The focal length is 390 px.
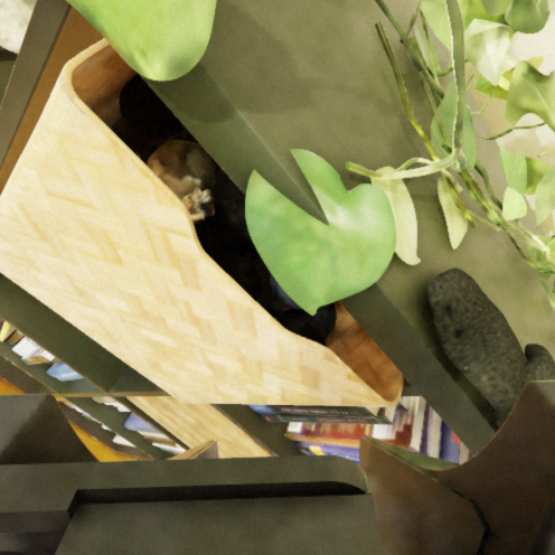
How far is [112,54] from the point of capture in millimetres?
223

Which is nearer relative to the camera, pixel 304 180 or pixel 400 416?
pixel 304 180

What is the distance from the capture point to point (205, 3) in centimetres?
13.4

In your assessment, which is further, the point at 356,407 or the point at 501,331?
the point at 356,407

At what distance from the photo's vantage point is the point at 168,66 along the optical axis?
15.8cm

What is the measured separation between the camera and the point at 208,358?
0.37 meters

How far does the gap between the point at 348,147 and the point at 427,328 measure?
0.14 metres

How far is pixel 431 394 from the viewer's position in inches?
12.22

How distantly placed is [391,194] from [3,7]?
0.45 metres

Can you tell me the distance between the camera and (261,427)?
61.5cm

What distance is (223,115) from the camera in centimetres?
20.0

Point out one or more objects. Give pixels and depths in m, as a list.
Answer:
- light tan container (153, 280): 0.297 m
- potted trailing plant (463, 12): 0.320 m

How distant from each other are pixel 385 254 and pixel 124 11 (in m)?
0.17

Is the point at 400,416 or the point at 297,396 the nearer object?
the point at 297,396

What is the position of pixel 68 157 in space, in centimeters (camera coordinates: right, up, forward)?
(-12.0, 7.0, 22.6)

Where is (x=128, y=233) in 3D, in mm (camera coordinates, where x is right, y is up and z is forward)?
(-99, 30, 262)

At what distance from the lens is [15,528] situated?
0.04 m

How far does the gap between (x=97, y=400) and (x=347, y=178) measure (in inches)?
42.19
